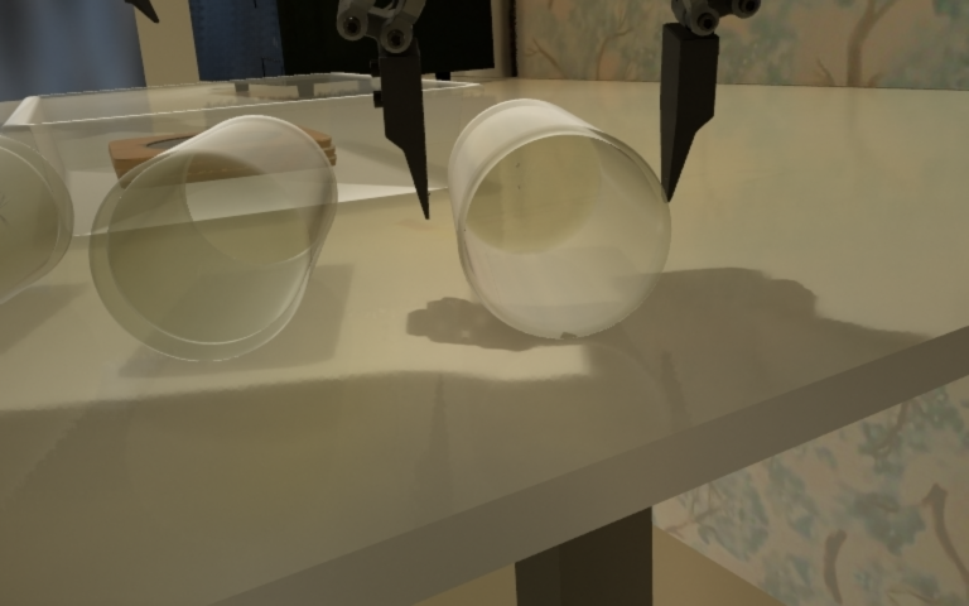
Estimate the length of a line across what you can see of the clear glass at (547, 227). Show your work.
Real span ≈ 6.2 cm
Endpoints: (498, 317), (601, 130)
Span in the image = √((601 - 498)² + (317 - 130)²) = 213 px
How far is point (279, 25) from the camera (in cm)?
134.7
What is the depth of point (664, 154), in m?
0.320
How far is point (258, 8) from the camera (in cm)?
140.9
